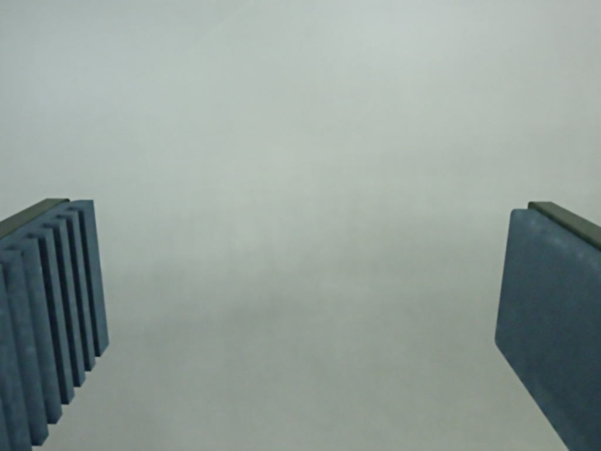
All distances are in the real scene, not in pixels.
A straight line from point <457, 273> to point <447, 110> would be 2.0in long.
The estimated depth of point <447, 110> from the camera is 6.2in.
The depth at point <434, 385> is 6.9in.
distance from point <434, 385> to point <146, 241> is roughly 4.1in
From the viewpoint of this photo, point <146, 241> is 6.7in away.
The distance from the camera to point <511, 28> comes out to 6.0in.
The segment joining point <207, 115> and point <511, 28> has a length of 3.6in.
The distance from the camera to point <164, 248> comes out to 6.7in.
